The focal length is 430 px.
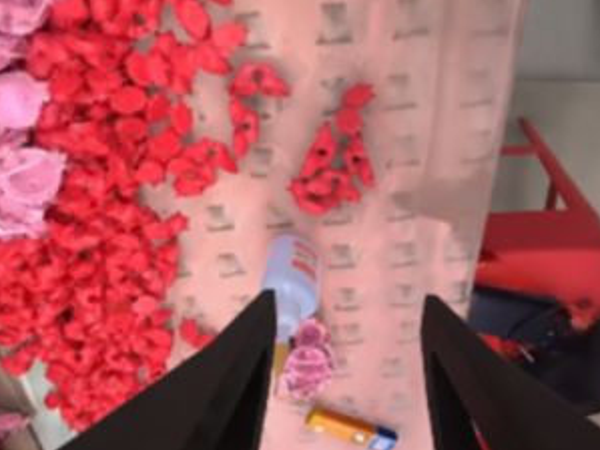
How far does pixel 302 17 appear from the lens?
8.24 inches

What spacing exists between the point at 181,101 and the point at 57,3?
6.7 cm

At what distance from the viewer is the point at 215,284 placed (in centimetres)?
30.6

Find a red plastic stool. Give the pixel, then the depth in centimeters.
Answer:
(586, 262), 56.0 centimeters

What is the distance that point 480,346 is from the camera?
0.084 meters

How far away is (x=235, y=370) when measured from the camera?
3.19 inches

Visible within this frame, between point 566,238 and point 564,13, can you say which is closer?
point 566,238

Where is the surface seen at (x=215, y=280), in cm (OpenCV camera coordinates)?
(-5.4, 3.6, 30.4)

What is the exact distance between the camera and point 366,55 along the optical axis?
0.707 feet

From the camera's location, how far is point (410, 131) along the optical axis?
0.770ft

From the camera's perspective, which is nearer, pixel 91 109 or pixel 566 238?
pixel 91 109

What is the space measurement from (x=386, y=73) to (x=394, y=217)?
8.9 cm

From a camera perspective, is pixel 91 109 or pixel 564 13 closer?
pixel 91 109

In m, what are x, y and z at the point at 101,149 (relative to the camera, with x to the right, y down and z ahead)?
(-0.099, -0.040, 0.228)

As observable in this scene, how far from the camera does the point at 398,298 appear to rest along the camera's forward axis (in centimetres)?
29.9

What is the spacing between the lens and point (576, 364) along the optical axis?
0.599 m

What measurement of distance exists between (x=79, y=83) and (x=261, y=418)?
0.592 feet

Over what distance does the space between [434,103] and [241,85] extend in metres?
0.103
